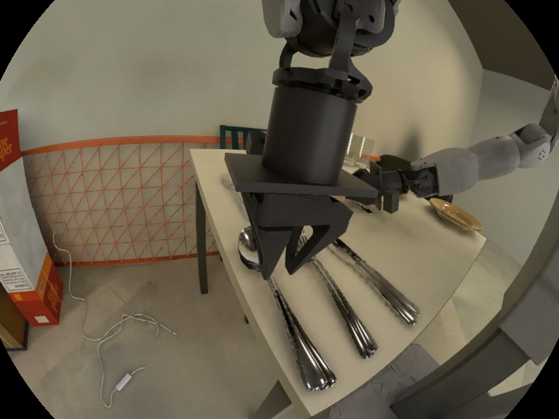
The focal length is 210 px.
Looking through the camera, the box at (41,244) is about 22in away.
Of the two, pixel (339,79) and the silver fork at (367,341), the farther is the silver fork at (367,341).
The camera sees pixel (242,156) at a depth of 6in.
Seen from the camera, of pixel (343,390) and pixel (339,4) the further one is pixel (343,390).
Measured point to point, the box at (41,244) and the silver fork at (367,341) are 52in apart.
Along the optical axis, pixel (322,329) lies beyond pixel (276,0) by 4in.
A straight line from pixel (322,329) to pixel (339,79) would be 8in long.
